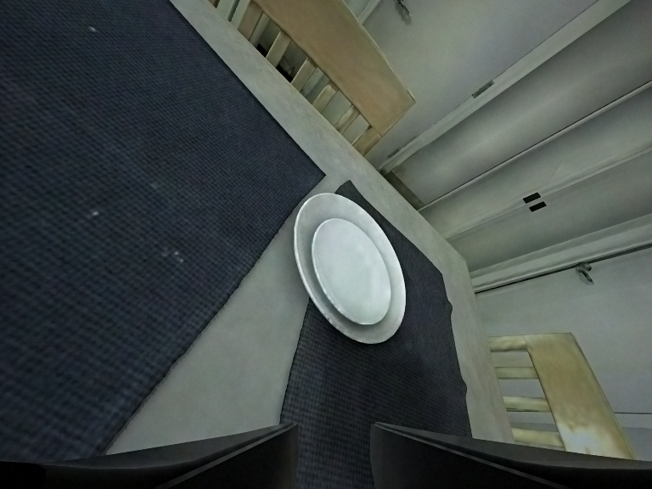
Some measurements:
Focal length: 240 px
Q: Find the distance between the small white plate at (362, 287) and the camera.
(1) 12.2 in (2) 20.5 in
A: (1) 12.2 in
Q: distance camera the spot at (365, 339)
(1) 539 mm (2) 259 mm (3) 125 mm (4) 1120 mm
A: (2) 259 mm
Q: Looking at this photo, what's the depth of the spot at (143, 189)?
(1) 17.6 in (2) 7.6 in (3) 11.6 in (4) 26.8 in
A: (2) 7.6 in
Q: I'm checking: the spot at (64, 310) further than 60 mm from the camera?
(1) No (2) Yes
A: (2) Yes
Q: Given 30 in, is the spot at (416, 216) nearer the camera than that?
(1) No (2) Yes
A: (2) Yes
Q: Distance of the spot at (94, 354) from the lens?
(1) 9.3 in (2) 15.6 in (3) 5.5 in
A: (3) 5.5 in
